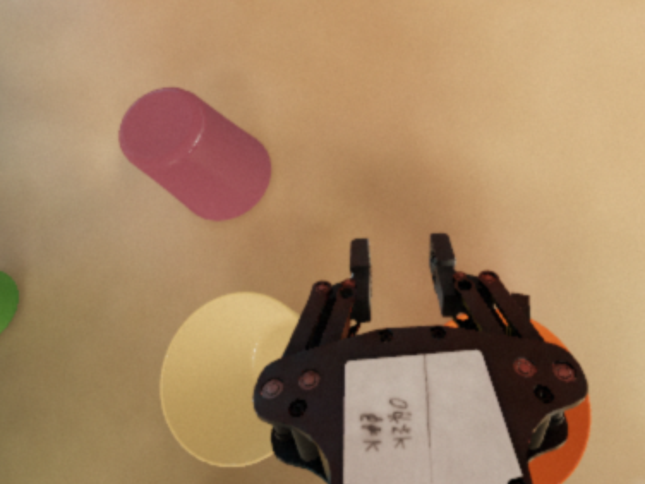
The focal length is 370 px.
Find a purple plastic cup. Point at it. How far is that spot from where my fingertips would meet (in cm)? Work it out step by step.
Where the fingertips would meet: pixel (400, 256), depth ≈ 16.4 cm
Purple plastic cup: pixel (184, 126), depth ≈ 22.6 cm
Forward = object depth - fingertip depth = 22.6 - 16.4 = 6.2 cm
Right of the fingertips ≈ -12.7 cm
Down from the fingertips ≈ -7.1 cm
Distance = √(forward² + right² + down²) = √(6.2² + (-12.7)² + (-7.1)²) = 15.8 cm
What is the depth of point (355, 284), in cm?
14.3
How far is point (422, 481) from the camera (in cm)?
8.2
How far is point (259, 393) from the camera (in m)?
0.101
